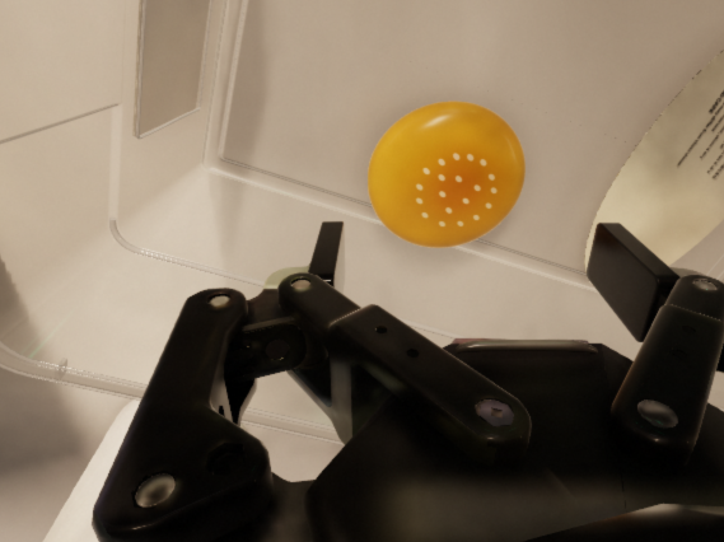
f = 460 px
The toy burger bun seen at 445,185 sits eight inches from the camera.
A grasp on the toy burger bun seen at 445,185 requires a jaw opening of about three inches.
